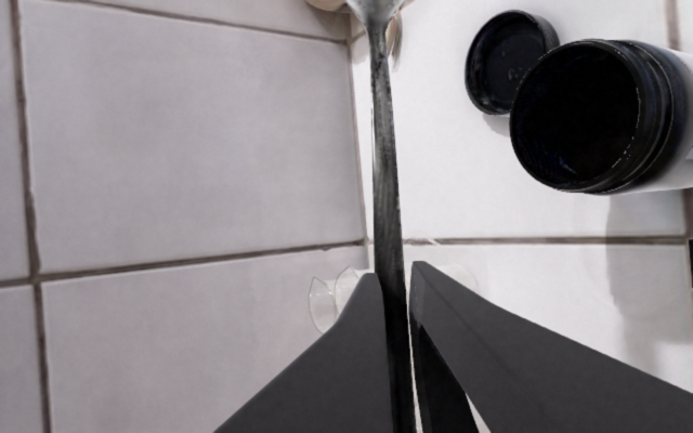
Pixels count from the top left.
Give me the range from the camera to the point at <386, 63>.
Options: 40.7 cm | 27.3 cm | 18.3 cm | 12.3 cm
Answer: 12.3 cm
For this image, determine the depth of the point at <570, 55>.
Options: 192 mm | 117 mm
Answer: 192 mm
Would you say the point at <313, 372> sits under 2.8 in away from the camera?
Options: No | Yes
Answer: Yes
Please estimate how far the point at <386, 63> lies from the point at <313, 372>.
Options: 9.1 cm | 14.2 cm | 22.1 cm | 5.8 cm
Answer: 9.1 cm
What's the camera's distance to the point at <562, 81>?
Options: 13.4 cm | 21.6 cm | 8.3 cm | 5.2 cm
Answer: 21.6 cm
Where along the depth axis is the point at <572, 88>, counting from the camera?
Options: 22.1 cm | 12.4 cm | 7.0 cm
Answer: 22.1 cm
